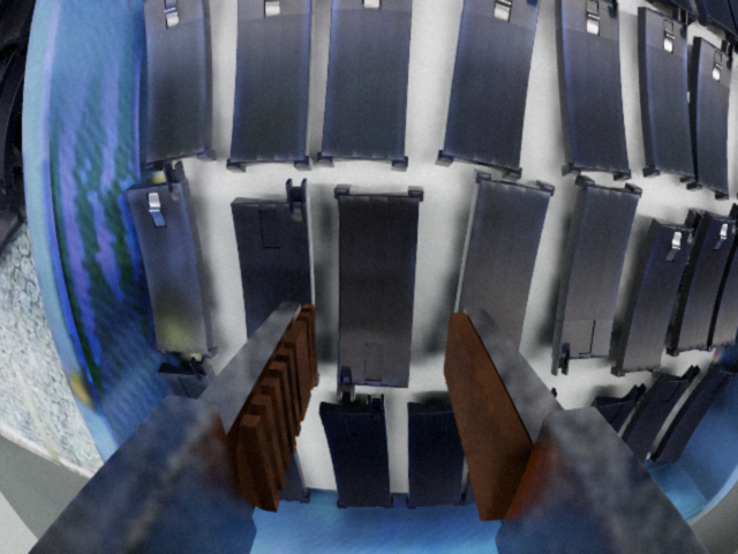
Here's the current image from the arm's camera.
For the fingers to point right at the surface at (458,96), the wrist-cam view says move up.
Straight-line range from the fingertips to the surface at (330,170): 4.5 centimetres.
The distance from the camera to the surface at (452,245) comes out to 9.2 centimetres.
